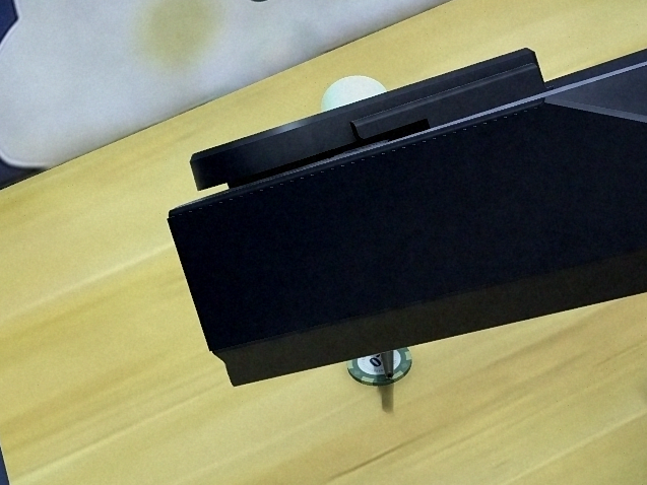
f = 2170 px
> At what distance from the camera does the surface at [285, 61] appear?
1.58 meters
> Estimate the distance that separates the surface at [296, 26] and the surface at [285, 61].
0.03 meters
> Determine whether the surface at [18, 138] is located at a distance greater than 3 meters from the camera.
No
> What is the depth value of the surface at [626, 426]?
1.26 meters
